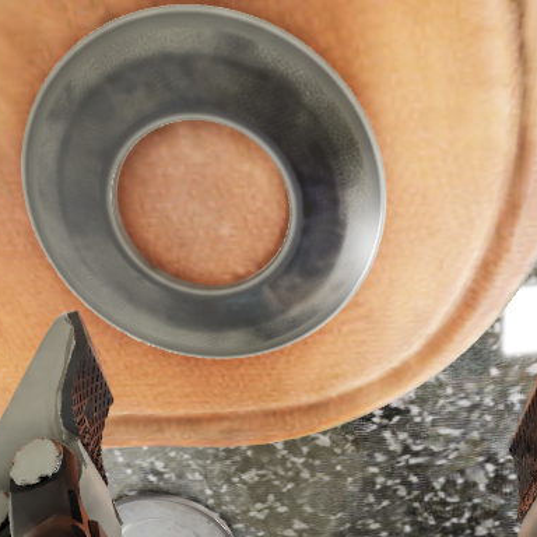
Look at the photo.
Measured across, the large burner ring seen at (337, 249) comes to 0.13 metres.
